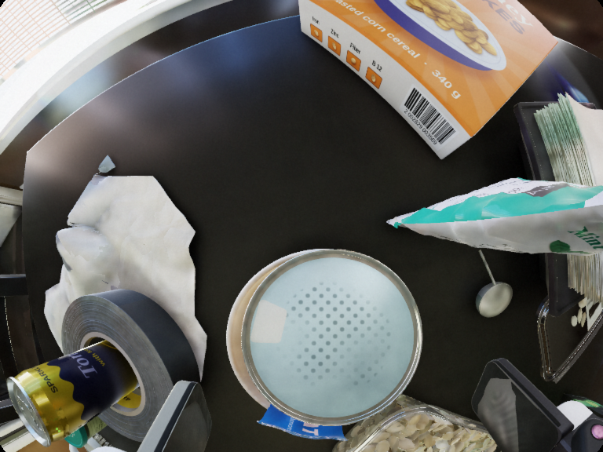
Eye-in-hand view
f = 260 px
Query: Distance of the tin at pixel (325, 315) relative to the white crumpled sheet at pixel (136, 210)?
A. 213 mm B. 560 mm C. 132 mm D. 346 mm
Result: A
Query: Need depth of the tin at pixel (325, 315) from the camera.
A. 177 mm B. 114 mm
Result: B
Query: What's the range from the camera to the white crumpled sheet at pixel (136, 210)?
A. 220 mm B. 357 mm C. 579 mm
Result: A
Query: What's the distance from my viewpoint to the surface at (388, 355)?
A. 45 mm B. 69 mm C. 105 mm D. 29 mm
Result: C
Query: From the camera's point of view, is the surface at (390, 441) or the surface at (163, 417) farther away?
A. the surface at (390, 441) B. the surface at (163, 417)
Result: A
